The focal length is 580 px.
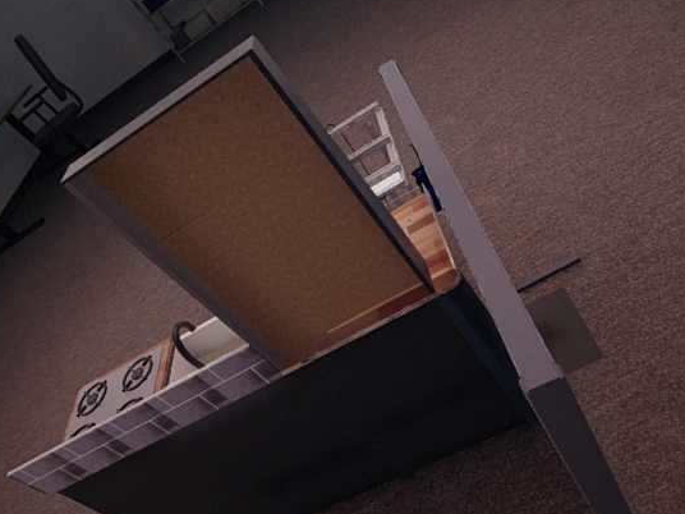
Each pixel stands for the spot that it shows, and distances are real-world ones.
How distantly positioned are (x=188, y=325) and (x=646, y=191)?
4.166 feet

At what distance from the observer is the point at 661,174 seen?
1.608 metres

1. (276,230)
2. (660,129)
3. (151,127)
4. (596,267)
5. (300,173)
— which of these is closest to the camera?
(151,127)

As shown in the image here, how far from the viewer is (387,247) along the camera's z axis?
1019mm

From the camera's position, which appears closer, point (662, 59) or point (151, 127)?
point (151, 127)

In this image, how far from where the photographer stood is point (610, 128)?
1840 millimetres

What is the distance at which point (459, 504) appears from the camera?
52.25 inches

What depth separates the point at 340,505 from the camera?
1.501m

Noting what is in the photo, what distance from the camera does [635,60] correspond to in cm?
198.5

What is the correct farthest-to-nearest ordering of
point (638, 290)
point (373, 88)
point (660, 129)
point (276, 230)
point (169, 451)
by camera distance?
point (373, 88) → point (660, 129) → point (638, 290) → point (169, 451) → point (276, 230)

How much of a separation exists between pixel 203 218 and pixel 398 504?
887 millimetres

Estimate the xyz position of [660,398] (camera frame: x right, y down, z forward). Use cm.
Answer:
(67.5, 30.0, 122.9)

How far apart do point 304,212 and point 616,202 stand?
3.545ft

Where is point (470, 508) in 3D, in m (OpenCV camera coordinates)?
(0.288, 0.562, 1.307)

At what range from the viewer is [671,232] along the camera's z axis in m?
1.472

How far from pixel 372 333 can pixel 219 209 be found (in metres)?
0.377

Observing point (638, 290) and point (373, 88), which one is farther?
point (373, 88)

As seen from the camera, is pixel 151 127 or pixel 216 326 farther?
pixel 216 326

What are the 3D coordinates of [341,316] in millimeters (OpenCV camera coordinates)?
(-1, 113, 1113)

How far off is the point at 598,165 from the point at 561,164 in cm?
12.4

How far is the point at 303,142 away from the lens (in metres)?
0.876

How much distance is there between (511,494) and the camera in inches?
50.22

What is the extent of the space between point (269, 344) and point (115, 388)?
53.4cm
